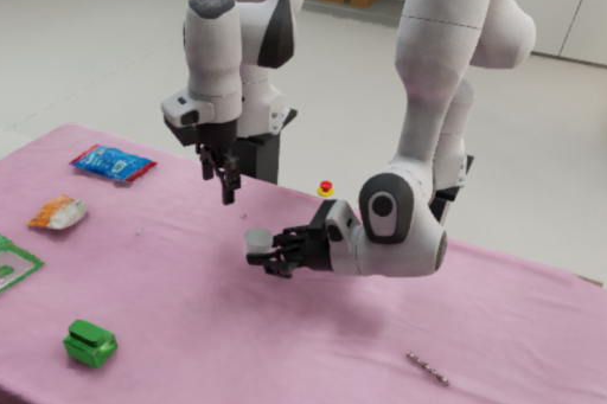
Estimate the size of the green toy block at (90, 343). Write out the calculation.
Actual size ≈ 7.5 cm
Edge pixels: (69, 333), (111, 354)
Size in the image = √((111 − 69)² + (354 − 333)²) = 47 px
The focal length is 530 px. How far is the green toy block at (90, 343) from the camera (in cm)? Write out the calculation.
Distance from the camera = focal length × actual size ÷ size in the image = 530 × 7.5 ÷ 47 = 84.6 cm
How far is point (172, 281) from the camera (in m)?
1.010
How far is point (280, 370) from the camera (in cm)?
86.4
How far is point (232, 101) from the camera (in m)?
0.855
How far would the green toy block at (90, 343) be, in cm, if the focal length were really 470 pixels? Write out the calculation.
Distance from the camera = focal length × actual size ÷ size in the image = 470 × 7.5 ÷ 47 = 75.0 cm
